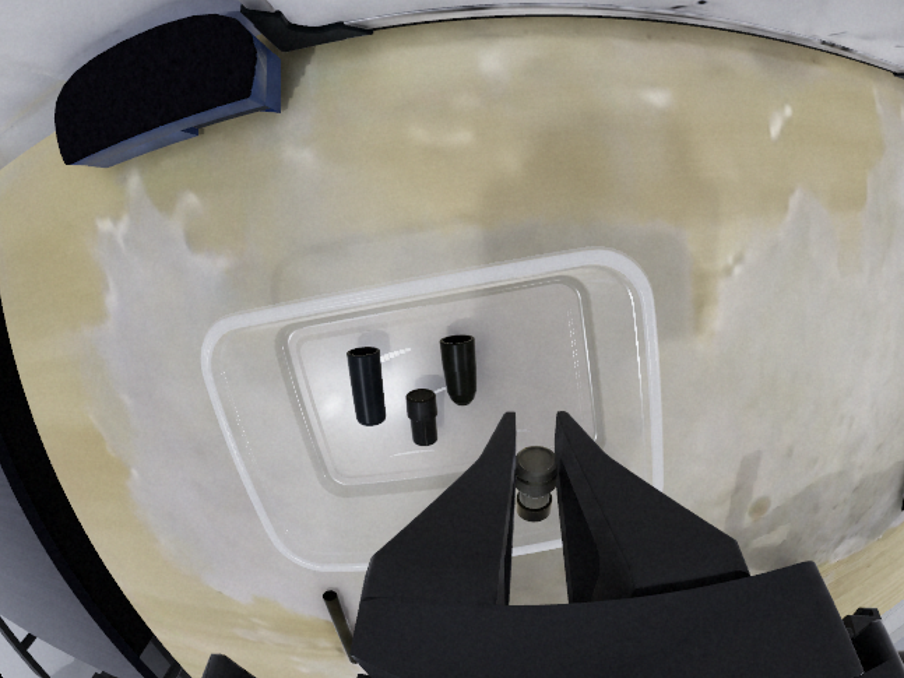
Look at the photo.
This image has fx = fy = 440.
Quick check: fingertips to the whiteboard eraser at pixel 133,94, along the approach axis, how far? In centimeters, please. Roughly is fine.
Estimated 4 cm.
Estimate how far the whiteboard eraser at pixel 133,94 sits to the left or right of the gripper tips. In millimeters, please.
Roughly 165 mm left for the whiteboard eraser at pixel 133,94.
